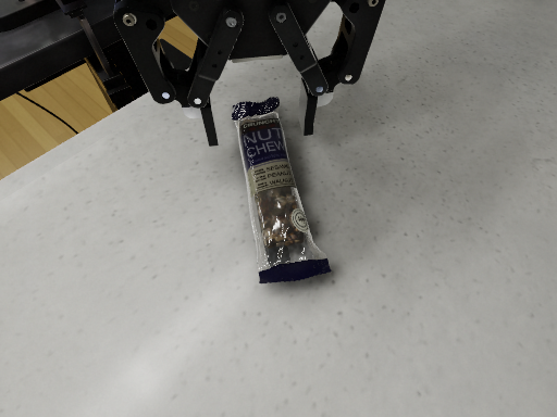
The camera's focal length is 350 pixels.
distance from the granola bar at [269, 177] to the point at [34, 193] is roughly 17.8 cm
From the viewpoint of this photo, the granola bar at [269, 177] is 24.9 cm away.
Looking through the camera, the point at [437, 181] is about 27.0 cm away.
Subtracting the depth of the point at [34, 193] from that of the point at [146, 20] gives -8.9 cm.
